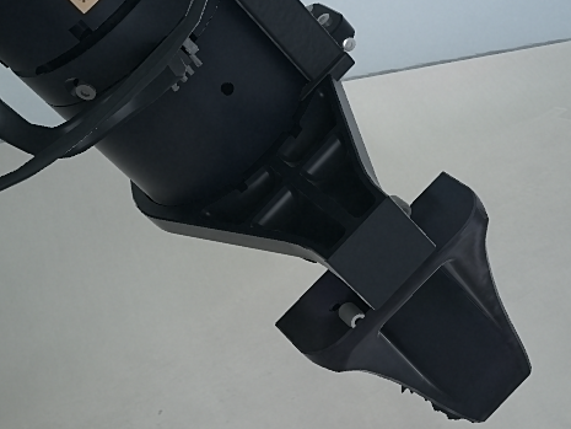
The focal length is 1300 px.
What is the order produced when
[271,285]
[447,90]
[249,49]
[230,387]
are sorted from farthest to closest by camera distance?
1. [447,90]
2. [271,285]
3. [230,387]
4. [249,49]

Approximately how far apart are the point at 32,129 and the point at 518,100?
0.725 metres

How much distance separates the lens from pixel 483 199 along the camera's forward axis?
853 millimetres

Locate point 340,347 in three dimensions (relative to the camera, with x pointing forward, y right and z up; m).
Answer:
(0.295, 0.013, -0.030)

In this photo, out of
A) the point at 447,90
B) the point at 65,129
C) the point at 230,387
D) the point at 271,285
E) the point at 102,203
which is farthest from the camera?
the point at 447,90

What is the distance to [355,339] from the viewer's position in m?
0.296

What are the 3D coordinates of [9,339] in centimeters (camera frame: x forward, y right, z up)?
(75.9, -16.1, -7.3)

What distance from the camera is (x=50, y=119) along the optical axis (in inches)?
38.67

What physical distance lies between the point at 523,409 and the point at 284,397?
128mm

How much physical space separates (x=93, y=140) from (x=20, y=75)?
3.9 cm

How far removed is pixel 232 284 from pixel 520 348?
1.504 ft

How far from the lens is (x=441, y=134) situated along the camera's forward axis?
0.931 metres

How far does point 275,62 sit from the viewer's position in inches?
12.83

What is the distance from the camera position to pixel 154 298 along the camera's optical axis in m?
0.784

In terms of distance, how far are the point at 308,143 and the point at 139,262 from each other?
19.94 inches

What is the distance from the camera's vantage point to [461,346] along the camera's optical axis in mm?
333

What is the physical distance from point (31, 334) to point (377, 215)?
0.514 metres

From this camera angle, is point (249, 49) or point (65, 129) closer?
point (65, 129)

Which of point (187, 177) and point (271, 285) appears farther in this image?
point (271, 285)

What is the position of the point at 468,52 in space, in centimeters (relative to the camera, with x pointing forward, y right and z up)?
(104.5, 14.8, 13.1)

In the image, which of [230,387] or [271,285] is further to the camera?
[271,285]

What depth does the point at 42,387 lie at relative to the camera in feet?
2.360

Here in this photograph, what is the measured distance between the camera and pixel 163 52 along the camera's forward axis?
0.915 feet
